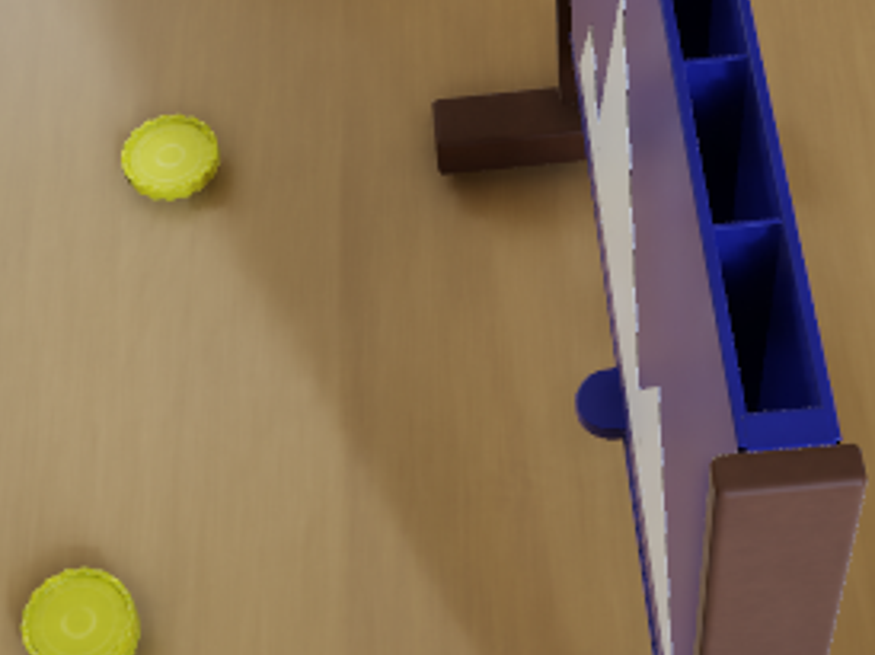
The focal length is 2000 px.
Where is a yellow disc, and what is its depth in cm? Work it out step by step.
Location: (164, 142)
Opposite edges: (122, 158), (219, 158)
Size in pixels = 219 − 122 = 97 px
Real size ≈ 3.3 cm
Distance from the camera = focal length × real size ÷ size in pixels = 2000 × 3.3 ÷ 97 = 68.0 cm
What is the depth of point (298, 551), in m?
0.570
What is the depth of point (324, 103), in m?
0.661
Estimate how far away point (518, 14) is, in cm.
67.3
